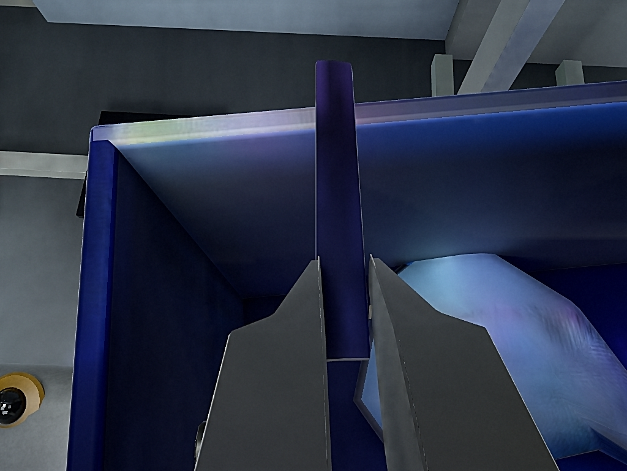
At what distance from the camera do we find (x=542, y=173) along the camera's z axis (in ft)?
0.891

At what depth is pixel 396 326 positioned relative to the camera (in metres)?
0.061

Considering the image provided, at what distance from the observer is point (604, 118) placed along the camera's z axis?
0.711ft

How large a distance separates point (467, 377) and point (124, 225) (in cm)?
18.2

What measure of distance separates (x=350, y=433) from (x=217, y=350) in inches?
8.21

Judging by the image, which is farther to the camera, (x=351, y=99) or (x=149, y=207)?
(x=149, y=207)

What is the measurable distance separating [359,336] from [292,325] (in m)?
0.029

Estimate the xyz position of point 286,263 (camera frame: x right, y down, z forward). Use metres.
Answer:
(-0.024, 0.025, 0.409)

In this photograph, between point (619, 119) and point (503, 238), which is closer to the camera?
point (619, 119)

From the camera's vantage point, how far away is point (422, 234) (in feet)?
1.196

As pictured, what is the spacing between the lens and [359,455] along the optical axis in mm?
487

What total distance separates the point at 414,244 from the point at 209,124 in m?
0.235

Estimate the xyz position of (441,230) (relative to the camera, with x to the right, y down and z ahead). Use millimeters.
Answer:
(101, -4, 360)

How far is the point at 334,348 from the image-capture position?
0.284 ft

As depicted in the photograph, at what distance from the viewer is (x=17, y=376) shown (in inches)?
22.24

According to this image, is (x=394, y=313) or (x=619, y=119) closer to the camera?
(x=394, y=313)

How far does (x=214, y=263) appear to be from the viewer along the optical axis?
38.7cm
